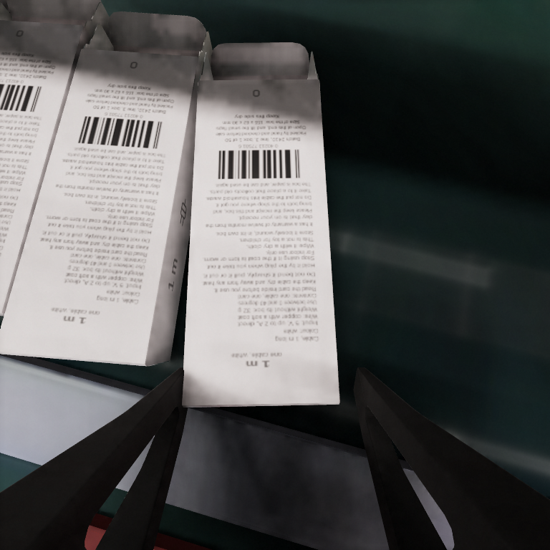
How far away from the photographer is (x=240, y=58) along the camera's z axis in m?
0.162

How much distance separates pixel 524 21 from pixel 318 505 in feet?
1.044

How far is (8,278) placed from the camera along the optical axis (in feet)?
0.386

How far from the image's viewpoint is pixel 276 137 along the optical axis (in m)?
0.133

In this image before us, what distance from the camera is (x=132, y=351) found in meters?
0.111

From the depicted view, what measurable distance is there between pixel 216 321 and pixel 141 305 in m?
0.033

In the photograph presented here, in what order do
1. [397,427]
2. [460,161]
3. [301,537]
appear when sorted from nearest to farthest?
1. [397,427]
2. [301,537]
3. [460,161]

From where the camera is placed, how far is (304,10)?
0.188 metres

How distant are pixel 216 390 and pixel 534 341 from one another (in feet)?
0.527

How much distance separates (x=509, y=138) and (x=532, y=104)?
0.031m

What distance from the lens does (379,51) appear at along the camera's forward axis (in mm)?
181

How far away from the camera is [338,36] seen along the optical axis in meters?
0.183

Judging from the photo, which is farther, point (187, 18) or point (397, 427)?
point (187, 18)

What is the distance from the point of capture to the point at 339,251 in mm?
151

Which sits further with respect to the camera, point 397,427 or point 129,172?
point 129,172

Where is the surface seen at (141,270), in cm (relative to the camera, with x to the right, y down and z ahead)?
(-5.8, -0.2, 11.9)

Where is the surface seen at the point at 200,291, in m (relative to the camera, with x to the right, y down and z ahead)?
(-0.032, 0.007, 0.117)
